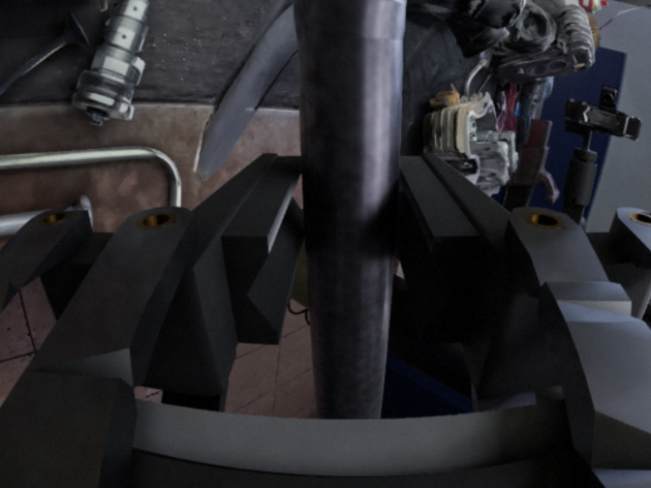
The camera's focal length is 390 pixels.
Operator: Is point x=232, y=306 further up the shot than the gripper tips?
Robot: No.
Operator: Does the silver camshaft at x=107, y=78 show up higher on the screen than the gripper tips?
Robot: Yes.
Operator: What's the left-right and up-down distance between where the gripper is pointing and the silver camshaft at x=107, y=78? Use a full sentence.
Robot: To center the silver camshaft at x=107, y=78 on the tool axis, the gripper moves 13.4 cm to the left and 3.8 cm up.
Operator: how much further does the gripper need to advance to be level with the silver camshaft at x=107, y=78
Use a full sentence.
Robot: The axial distance from the jaws to the silver camshaft at x=107, y=78 is 8.8 cm.
